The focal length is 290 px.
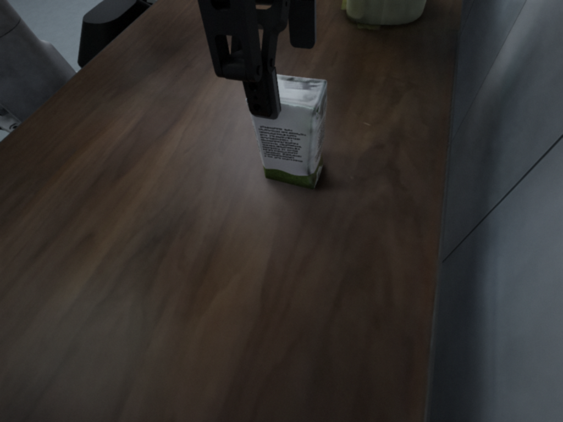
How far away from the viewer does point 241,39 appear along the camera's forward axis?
0.145m

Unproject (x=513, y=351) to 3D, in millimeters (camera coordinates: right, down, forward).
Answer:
(185, 112, 234)

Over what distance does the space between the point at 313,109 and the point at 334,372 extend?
0.206 meters

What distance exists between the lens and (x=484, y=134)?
1.588ft

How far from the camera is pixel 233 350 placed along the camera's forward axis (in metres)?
0.243

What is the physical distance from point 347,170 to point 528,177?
175mm

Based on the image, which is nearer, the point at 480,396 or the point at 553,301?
the point at 553,301

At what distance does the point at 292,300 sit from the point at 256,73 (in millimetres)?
184

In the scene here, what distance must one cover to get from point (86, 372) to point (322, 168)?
29.2cm

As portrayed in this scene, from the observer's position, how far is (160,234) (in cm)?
31.0

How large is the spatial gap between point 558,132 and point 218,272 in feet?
1.095

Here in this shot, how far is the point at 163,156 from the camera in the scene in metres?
0.372

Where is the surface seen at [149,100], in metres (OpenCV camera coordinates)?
(-0.197, -0.165, 0.438)

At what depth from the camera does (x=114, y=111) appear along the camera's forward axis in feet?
1.418

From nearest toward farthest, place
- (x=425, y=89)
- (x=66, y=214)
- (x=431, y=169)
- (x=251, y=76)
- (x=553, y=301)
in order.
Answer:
(x=251, y=76)
(x=553, y=301)
(x=431, y=169)
(x=66, y=214)
(x=425, y=89)

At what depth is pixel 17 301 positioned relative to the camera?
28.7cm

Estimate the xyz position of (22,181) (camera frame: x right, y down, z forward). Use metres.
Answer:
(-0.330, -0.037, 0.375)

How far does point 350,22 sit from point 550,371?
0.522m

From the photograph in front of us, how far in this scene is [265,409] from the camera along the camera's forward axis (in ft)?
0.718

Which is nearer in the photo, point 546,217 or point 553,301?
point 553,301

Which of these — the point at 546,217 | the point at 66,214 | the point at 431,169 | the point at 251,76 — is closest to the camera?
the point at 251,76

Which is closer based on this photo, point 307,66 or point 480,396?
point 480,396

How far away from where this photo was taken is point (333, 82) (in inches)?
16.33
